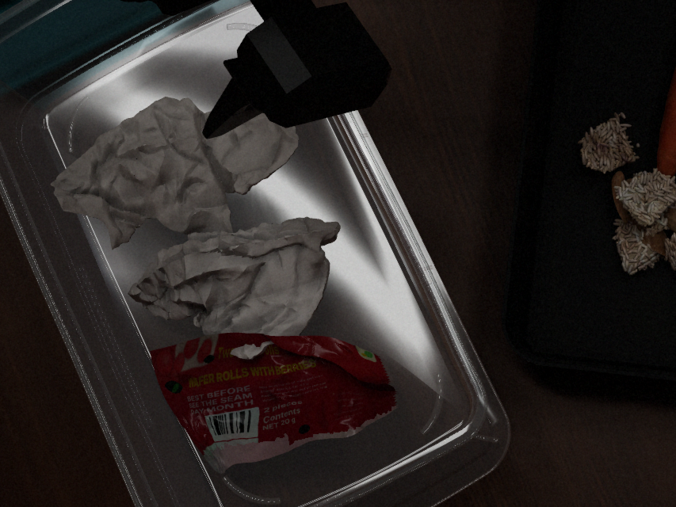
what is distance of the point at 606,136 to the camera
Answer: Somewhere near 92.7 cm.
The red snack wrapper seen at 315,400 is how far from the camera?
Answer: Maybe 89.5 cm.
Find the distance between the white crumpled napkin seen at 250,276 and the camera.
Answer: Maybe 91.8 cm.
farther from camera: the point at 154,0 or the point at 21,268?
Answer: The point at 21,268 is further.
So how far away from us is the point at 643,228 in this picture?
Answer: Somewhere near 91.2 cm.
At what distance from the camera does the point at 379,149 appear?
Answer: The camera is 96.0 cm from the point at 379,149.
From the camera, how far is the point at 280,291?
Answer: 92.4 cm.
